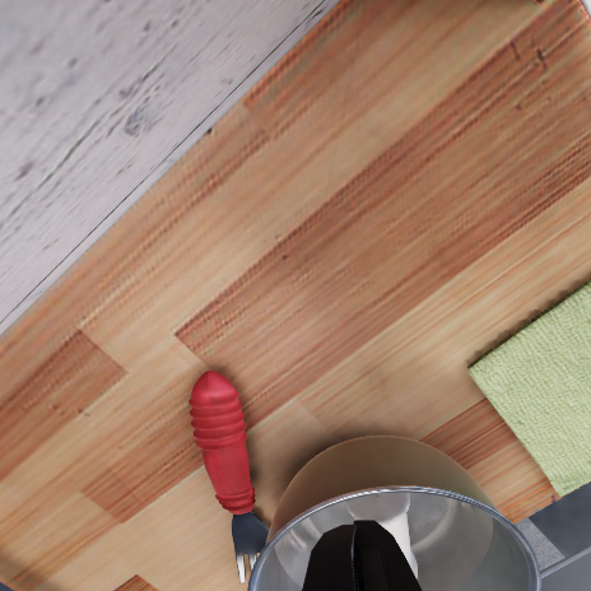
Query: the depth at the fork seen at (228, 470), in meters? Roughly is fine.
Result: Looks like 0.18 meters.
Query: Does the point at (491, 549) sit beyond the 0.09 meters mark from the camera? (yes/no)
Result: yes
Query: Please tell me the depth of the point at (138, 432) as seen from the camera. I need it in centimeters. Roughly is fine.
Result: The depth is 19 centimeters.
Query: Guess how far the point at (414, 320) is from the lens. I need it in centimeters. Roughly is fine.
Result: It's roughly 17 centimeters from the lens.
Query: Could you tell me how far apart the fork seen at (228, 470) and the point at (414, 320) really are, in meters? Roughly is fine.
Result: Straight line: 0.11 meters.
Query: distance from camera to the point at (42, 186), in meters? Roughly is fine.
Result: About 0.09 meters.
